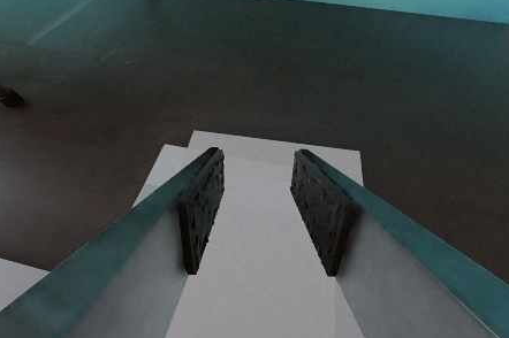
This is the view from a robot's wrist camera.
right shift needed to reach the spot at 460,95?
Yes.
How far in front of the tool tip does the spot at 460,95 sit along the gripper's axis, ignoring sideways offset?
Around 5.0 in to go.
